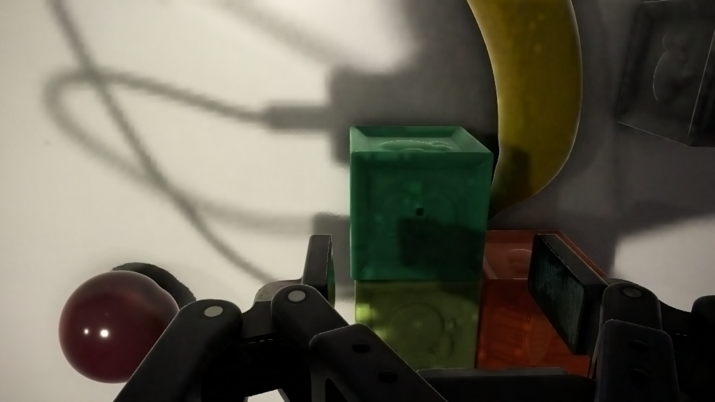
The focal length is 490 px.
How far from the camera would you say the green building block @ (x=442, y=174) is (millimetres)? ~188 millimetres
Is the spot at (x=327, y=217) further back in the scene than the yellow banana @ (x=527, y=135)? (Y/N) Y
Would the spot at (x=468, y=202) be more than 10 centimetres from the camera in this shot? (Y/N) Y
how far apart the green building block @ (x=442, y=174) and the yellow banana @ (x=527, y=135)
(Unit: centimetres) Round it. ~4 centimetres
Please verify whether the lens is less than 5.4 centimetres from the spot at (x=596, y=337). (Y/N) N
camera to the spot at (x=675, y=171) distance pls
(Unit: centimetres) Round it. ~24 centimetres
